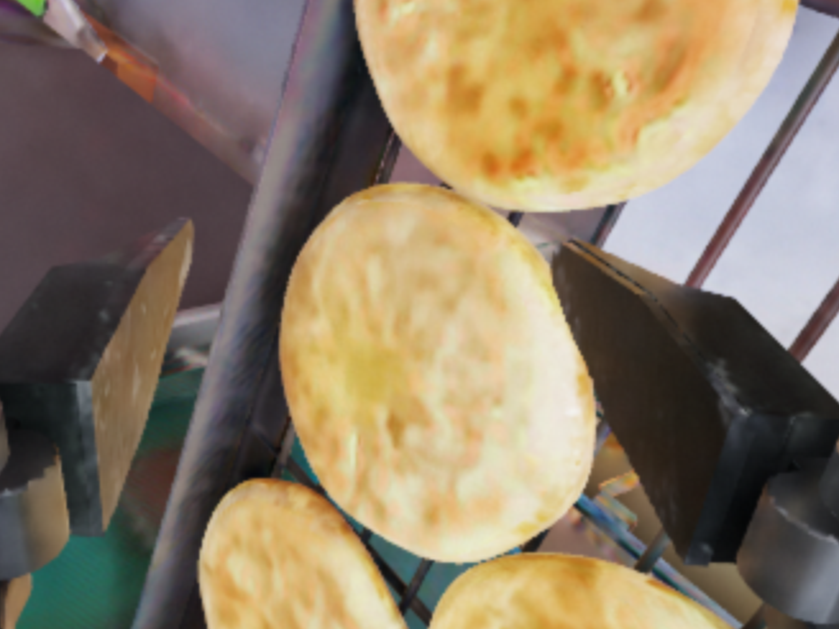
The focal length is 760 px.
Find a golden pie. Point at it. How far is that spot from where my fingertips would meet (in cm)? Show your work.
Where the fingertips would meet: at (373, 242), depth ≈ 13.5 cm
Golden pie: at (392, 336), depth ≈ 23.2 cm
Ahead = object depth − fingertip depth = 23.2 − 13.5 = 9.7 cm
Right of the fingertips ≈ 1.3 cm
Down from the fingertips ≈ 2.6 cm
Straight-line distance = √(ahead² + right² + down²) = √(9.7² + 1.3² + 2.6²) = 10.1 cm
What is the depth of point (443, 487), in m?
0.225
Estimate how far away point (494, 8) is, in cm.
19.5
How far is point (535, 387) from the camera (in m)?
0.200
